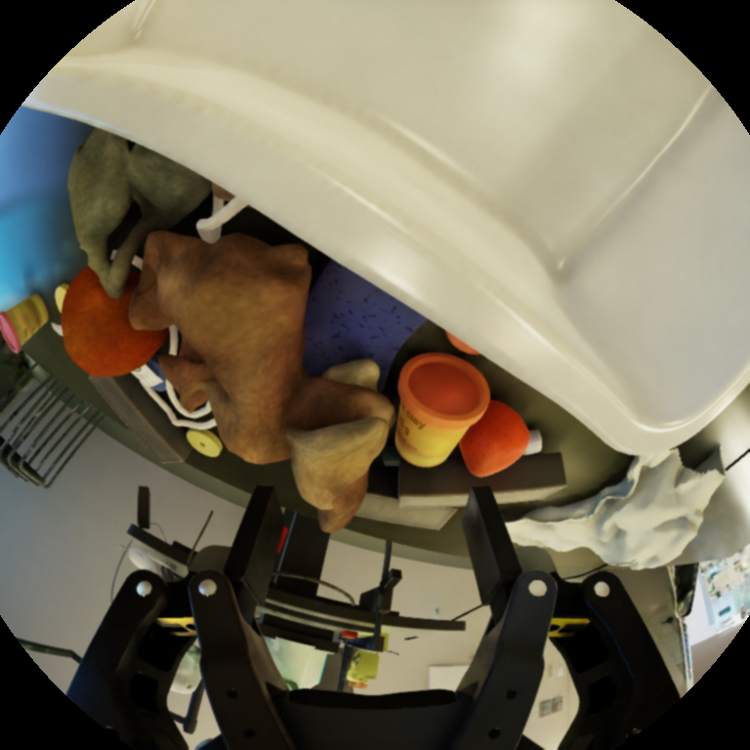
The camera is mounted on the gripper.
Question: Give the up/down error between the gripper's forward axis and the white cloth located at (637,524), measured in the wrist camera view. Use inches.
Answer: down by 5.3

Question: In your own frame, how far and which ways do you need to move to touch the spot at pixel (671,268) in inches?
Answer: right by 5.0, up by 3.7, forward by 0.5

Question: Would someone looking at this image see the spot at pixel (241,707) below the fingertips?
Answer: yes

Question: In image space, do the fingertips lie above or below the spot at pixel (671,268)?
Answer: below

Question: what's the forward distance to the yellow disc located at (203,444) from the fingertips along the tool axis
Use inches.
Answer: 5.4

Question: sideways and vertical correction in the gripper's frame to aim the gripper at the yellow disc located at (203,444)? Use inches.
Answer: left by 6.8, down by 3.6

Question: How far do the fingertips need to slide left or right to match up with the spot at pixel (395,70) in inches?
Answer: right by 0.4

